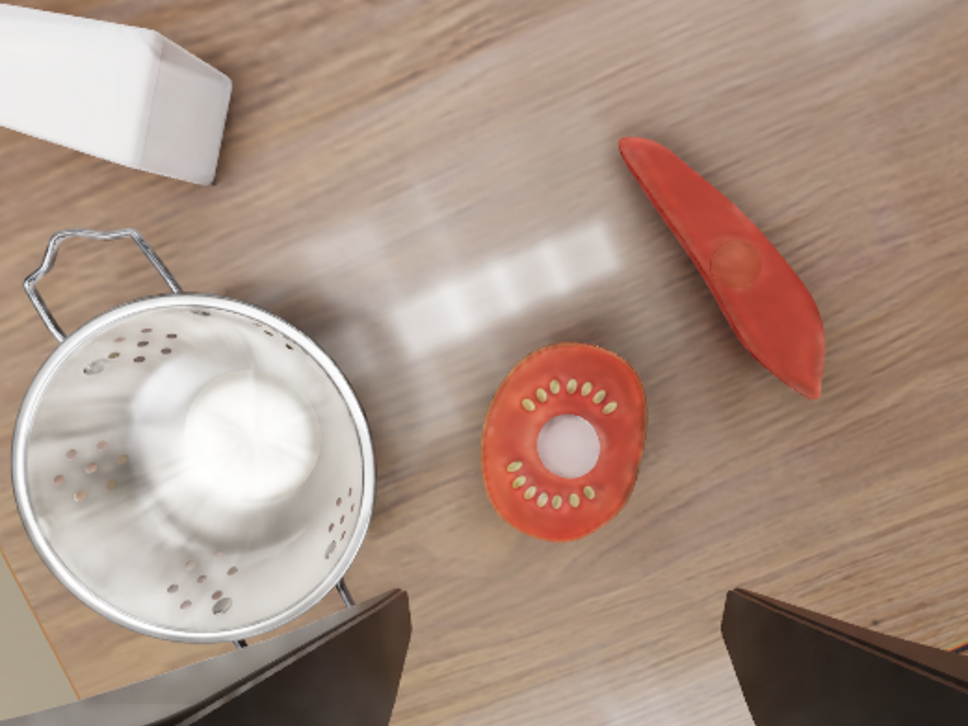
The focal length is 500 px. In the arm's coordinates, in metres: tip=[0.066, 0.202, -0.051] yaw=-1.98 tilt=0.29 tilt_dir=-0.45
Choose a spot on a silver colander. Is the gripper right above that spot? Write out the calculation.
Silver colander: pixel (259, 452)
Where the gripper would land: (555, 500)
Offset right in the image ≈ -0.099 m
Offset up in the image ≈ 0.005 m
Image right, in the arm's axes = (cos(yaw), sin(yaw)) = (cos(-1.98), sin(-1.98)) = (-0.398, -0.917)
Image up, in the arm's axes = (-sin(yaw), cos(yaw)) = (0.917, -0.398)
Move = offset right × image right + offset up × image up = -0.099 × (-0.398, -0.917) + 0.005 × (0.917, -0.398) = (0.044, 0.089) m
New position = tip + move = (0.066, 0.202) + (0.044, 0.089) = (0.110, 0.291) m
Length of the move = √(0.044² + 0.089²) = 0.099 m
Lined up (within 0.02 m)? 0.099 ≥ 0.02, so no
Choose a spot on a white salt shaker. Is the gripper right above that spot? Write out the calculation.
White salt shaker: pixel (121, 116)
Where the gripper would land: (555, 500)
Offset right in the image ≈ -0.114 m
Offset up in the image ≈ 0.107 m
Image right, in the arm's axes = (cos(yaw), sin(yaw)) = (cos(-1.98), sin(-1.98)) = (-0.398, -0.917)
Image up, in the arm's axes = (-sin(yaw), cos(yaw)) = (0.917, -0.398)
Move = offset right × image right + offset up × image up = -0.114 × (-0.398, -0.917) + 0.107 × (0.917, -0.398) = (0.143, 0.062) m
New position = tip + move = (0.066, 0.202) + (0.143, 0.062) = (0.209, 0.264) m
Length of the move = √(0.143² + 0.062²) = 0.156 m
Lined up (within 0.02 m)? 0.156 ≥ 0.02, so no
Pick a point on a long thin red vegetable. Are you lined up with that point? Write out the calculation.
Long thin red vegetable: pixel (790, 327)
Where the gripper would land: (555, 500)
Offset right in the image ≈ 0.073 m
Offset up in the image ≈ 0.049 m
Image right, in the arm's axes = (cos(yaw), sin(yaw)) = (cos(-1.98), sin(-1.98)) = (-0.398, -0.917)
Image up, in the arm's axes = (-sin(yaw), cos(yaw)) = (0.917, -0.398)
Move = offset right × image right + offset up × image up = 0.073 × (-0.398, -0.917) + 0.049 × (0.917, -0.398) = (0.016, -0.086) m
New position = tip + move = (0.066, 0.202) + (0.016, -0.086) = (0.082, 0.116) m
Length of the move = √(0.016² + (-0.086)²) = 0.087 m
Lined up (within 0.02 m)? 0.087 ≥ 0.02, so no
